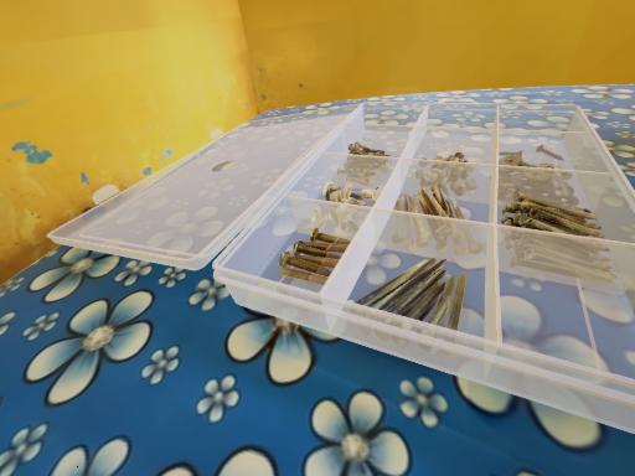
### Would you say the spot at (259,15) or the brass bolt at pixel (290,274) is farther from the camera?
The spot at (259,15)

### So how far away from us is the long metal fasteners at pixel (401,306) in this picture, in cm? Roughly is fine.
Approximately 13 centimetres

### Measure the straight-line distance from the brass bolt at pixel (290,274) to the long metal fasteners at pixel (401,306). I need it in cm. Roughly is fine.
Approximately 6 centimetres

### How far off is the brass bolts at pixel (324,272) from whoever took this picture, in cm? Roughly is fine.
Approximately 16 centimetres

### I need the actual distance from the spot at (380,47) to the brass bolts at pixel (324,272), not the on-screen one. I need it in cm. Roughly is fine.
Approximately 133 centimetres

